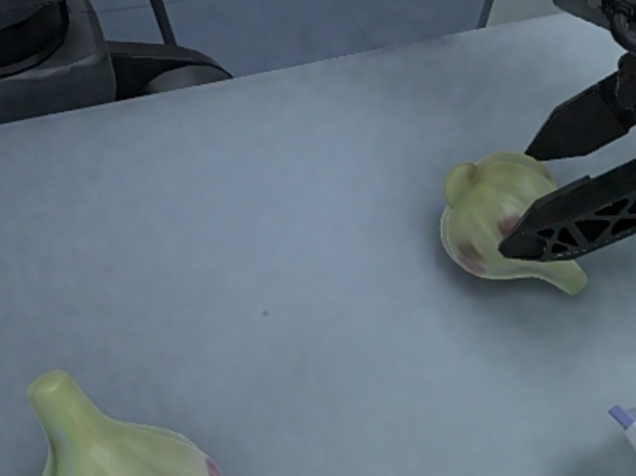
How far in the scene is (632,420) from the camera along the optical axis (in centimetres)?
25.4

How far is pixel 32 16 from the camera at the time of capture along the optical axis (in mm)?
412

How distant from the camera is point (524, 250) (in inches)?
11.41

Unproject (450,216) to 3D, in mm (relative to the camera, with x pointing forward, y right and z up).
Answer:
(333, 65, 11)

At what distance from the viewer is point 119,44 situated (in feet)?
1.698

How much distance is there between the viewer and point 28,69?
42.9 cm

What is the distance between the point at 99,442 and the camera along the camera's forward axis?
231mm

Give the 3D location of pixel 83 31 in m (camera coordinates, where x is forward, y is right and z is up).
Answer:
(0.452, -0.147, 0.132)

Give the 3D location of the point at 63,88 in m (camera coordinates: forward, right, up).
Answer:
(0.440, -0.153, 0.093)

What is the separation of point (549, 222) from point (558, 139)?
0.089 meters

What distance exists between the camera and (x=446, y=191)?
333 millimetres

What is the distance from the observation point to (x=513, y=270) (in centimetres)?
32.6

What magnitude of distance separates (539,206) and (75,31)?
324 millimetres

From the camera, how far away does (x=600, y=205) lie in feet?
0.822
